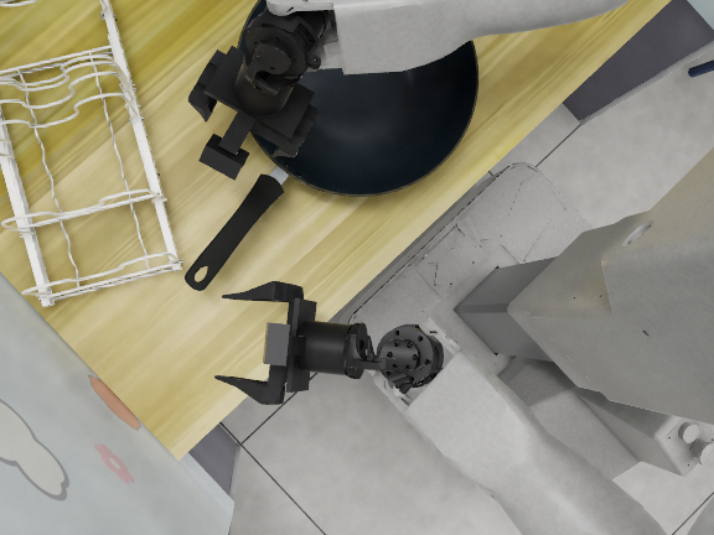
Question: How far would I have to move to get from the spot at pixel (267, 66) to the white wire rack at (10, 167) in a straight line?
Answer: Approx. 44.7 cm.

Question: Find the distance between the white wire rack at (10, 167) and the camera.
Answer: Approx. 110.3 cm.

Question: what depth is the spot at pixel (707, 229) at
Answer: Approx. 61.1 cm.

Question: depth of the spot at pixel (631, 510)
Answer: Approx. 84.6 cm.

Question: Say which is nearer to the lens: the spot at pixel (581, 36) or the spot at pixel (267, 66).
Answer: The spot at pixel (267, 66).

Question: What's the z-distance of the spot at pixel (482, 420) from the camera?
Answer: Approx. 88.3 cm.

Question: How much distance separates the camera from the spot at pixel (11, 29)?
Answer: Approx. 114.7 cm.

